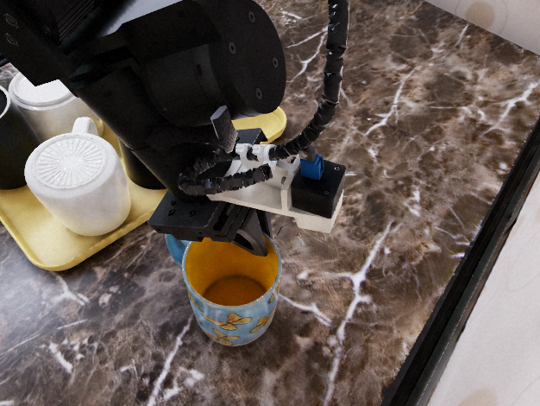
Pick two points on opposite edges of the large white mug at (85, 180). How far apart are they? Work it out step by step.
Physical size ≈ 9.1 cm
Opposite edges: (47, 209), (118, 156)
Size in pixels = √((118 − 47)² + (209 − 156)²) = 89 px
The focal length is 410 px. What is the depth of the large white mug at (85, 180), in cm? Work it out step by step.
Depth = focal length × physical size / size in pixels = 410 × 9.1 / 89 = 41.9 cm
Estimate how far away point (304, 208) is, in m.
0.285
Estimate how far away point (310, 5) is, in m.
0.775
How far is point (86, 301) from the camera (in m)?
0.458
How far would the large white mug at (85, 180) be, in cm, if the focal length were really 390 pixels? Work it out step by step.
Depth = focal length × physical size / size in pixels = 390 × 9.1 / 89 = 39.9 cm
